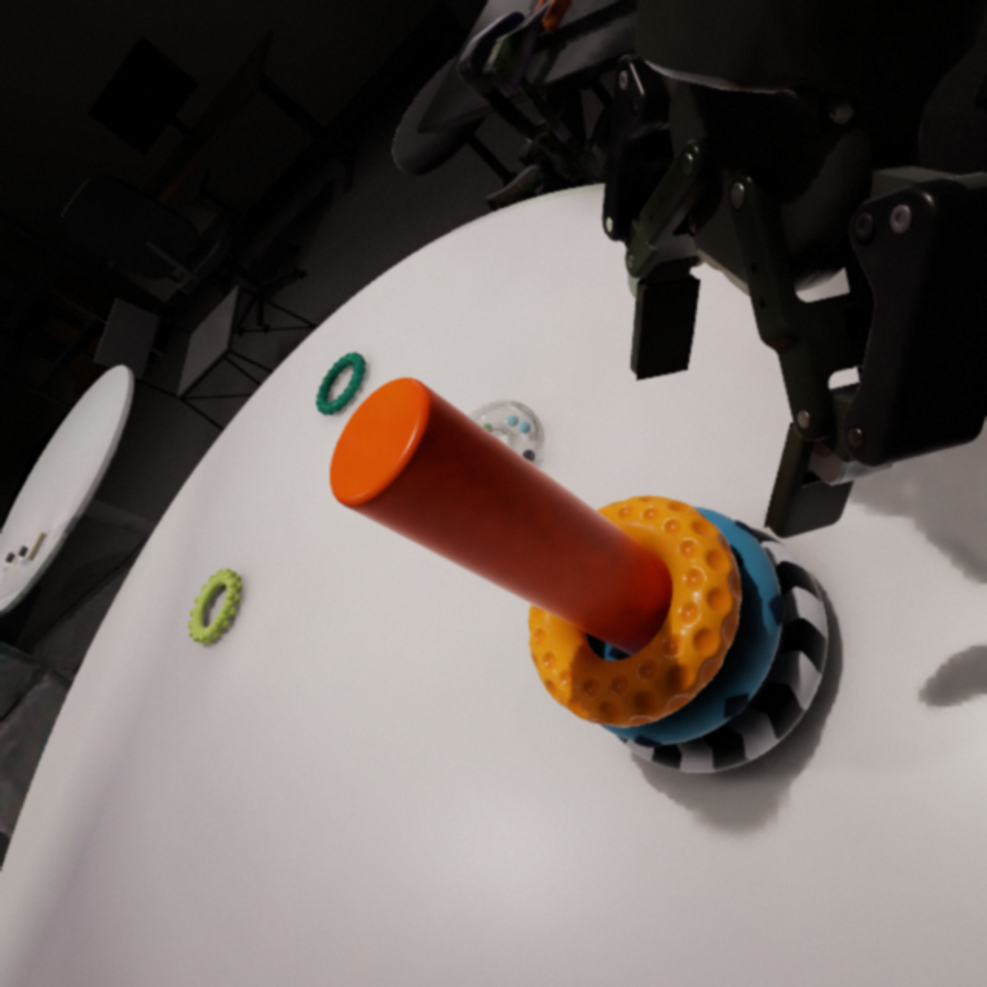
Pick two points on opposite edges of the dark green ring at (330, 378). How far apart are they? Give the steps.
Actual size ≈ 6.3 cm
Opposite edges: (319, 411), (363, 356)
Apparent size = √((363 − 319)² + (411 − 356)²) = 70 px
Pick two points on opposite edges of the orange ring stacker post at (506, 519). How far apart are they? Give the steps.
Actual size ≈ 3.8 cm
Opposite edges: (477, 575), (535, 465)
Apparent size = √((535 − 477)² + (575 − 465)²) = 124 px
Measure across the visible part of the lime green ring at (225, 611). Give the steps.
Actual size ≈ 6.8 cm
Opposite edges: (200, 644), (228, 569)
Apparent size = √((228 − 200)² + (644 − 569)²) = 80 px
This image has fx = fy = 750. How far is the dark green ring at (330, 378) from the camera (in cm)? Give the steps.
Distance from the camera = focal length × actual size / apparent size = 750 × 6.3 / 70 = 67.5 cm
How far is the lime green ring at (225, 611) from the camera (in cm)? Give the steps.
Distance from the camera = focal length × actual size / apparent size = 750 × 6.8 / 80 = 63.8 cm
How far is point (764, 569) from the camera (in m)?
0.274
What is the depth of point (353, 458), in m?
0.207
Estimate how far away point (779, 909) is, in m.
0.262
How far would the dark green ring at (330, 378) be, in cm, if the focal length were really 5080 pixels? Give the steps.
Distance from the camera = focal length × actual size / apparent size = 5080 × 6.3 / 70 = 457.2 cm
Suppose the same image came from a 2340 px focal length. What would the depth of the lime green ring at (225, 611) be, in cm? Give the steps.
Distance from the camera = focal length × actual size / apparent size = 2340 × 6.8 / 80 = 198.9 cm
